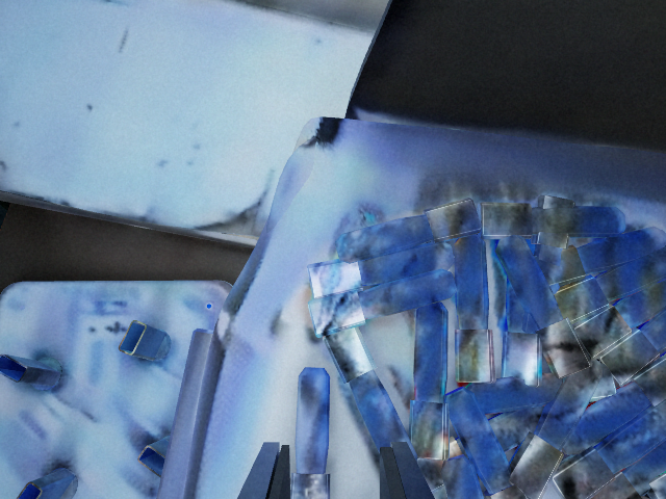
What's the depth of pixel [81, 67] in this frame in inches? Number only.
13.7
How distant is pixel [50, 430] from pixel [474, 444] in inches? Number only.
10.0
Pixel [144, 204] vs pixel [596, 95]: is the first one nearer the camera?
No
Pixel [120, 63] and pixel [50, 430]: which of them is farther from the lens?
pixel [120, 63]
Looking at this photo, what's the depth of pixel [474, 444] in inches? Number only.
6.5
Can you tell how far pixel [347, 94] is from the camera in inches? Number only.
13.6
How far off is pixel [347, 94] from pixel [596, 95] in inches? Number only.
8.2
